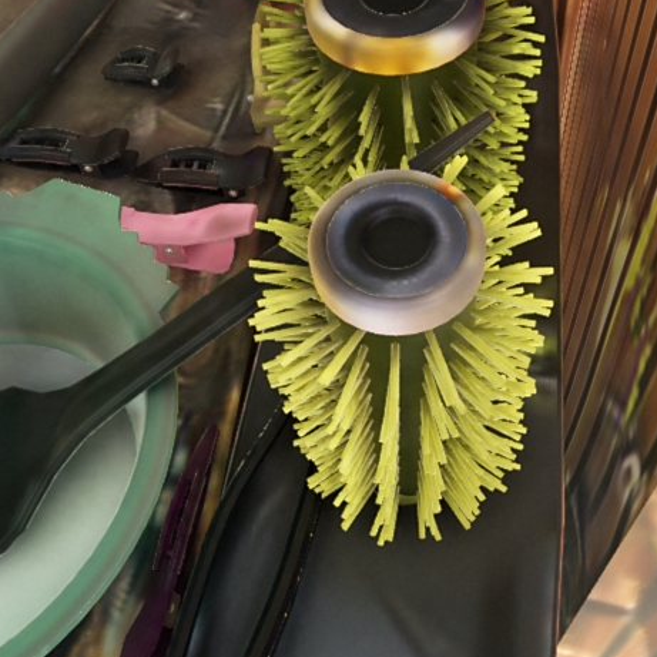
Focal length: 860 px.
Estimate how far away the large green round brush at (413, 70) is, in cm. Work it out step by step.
Physical size ≈ 5.4 cm
Edge pixels: (268, 88), (507, 59)
Apparent size = sqrt((507 - 268)^2 + (88 - 59)^2) = 241 px
Distance from the camera = focal length * physical size / apparent size = 860 * 5.4 / 241 = 19.3 cm
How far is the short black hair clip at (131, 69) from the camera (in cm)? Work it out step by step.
Physical size ≈ 3.4 cm
Edge pixels: (101, 71), (186, 68)
Apparent size = sqrt((186 - 101)^2 + (71 - 68)^2) = 85 px
Distance from the camera = focal length * physical size / apparent size = 860 * 3.4 / 85 = 34.4 cm
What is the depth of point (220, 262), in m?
0.292
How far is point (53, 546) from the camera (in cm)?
22.8
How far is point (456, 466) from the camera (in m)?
0.189
